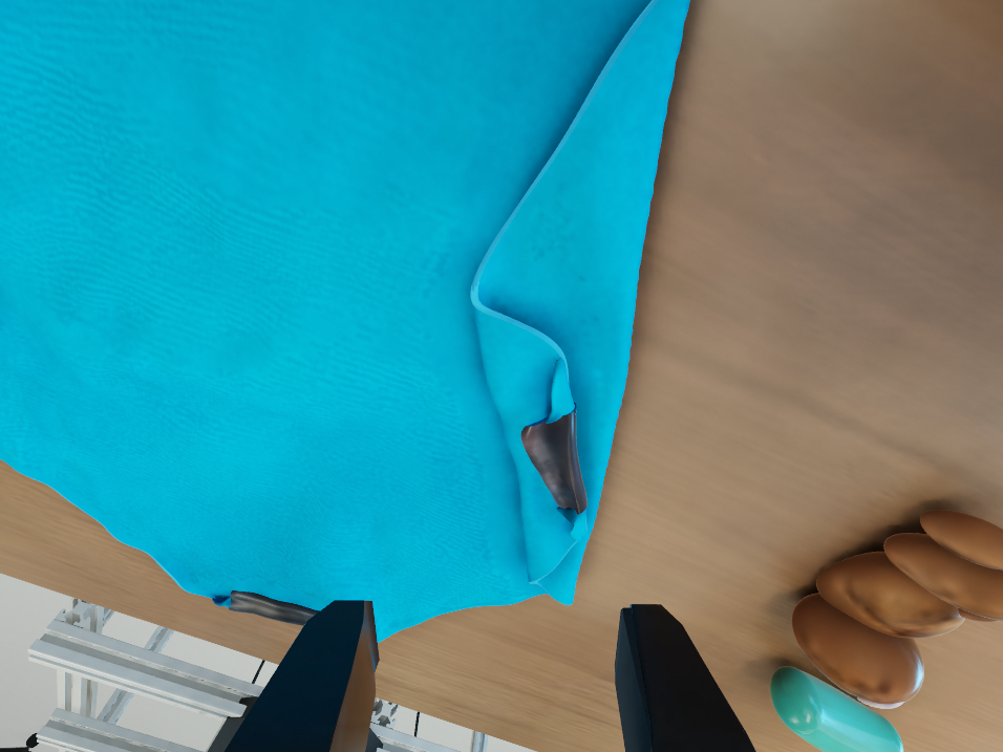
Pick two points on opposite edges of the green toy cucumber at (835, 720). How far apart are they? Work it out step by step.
Actual size: about 2.7 cm
Edges: (819, 749), (849, 697)
Apparent size = sqrt((849 - 819)^2 + (749 - 697)^2) = 60 px
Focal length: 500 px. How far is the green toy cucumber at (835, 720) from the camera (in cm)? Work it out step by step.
Distance from the camera = focal length * actual size / apparent size = 500 * 2.7 / 60 = 22.5 cm
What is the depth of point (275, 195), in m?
0.131
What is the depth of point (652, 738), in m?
0.080
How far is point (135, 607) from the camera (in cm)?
26.7
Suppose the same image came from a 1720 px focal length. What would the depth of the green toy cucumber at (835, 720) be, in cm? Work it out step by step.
Distance from the camera = focal length * actual size / apparent size = 1720 * 2.7 / 60 = 77.4 cm
